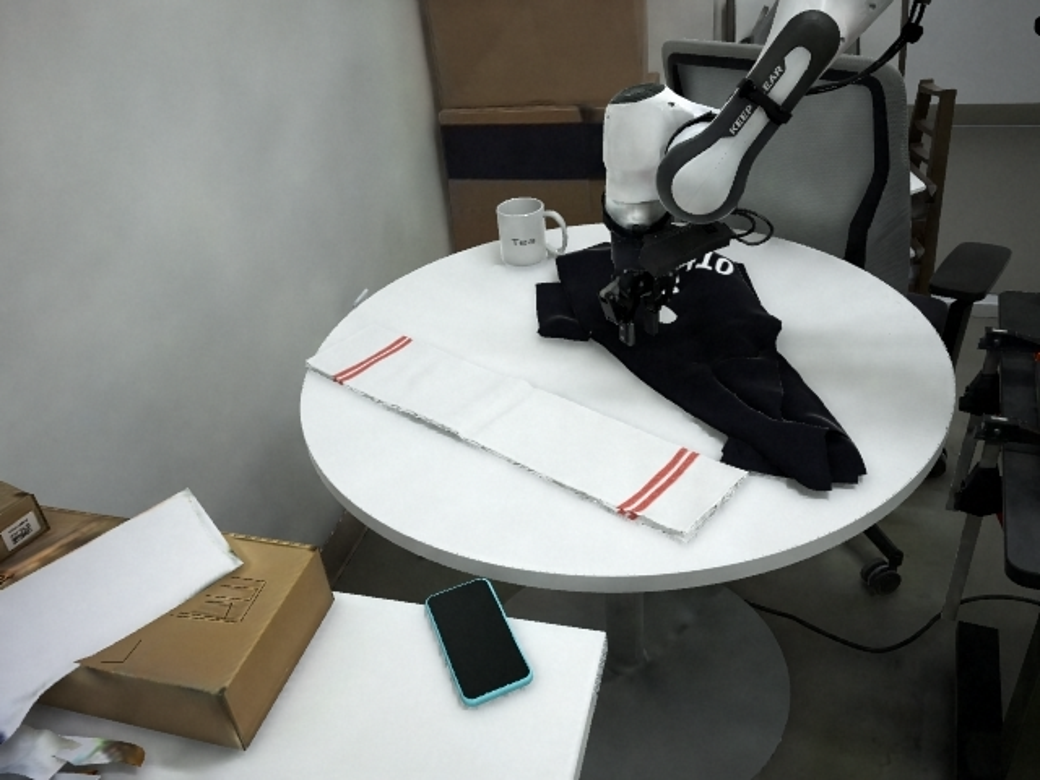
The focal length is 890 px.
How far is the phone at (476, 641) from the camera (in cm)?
84.2
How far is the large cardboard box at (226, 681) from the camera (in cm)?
82.3
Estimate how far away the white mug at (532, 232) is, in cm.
153.1
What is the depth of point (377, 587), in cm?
196.9
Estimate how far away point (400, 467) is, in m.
1.109
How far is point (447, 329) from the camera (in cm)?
139.2
